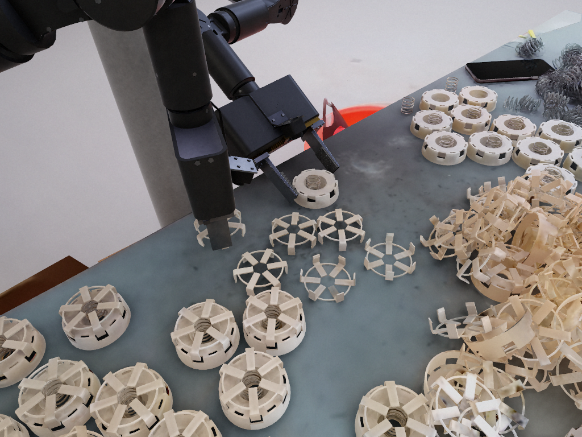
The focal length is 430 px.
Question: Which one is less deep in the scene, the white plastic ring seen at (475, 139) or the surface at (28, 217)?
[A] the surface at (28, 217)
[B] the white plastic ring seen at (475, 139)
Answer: B

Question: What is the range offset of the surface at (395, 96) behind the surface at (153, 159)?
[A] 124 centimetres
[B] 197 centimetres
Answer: A

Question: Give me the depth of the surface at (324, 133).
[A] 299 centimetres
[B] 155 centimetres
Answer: B

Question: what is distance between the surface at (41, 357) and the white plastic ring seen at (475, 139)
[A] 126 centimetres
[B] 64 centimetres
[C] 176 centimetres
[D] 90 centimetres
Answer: B

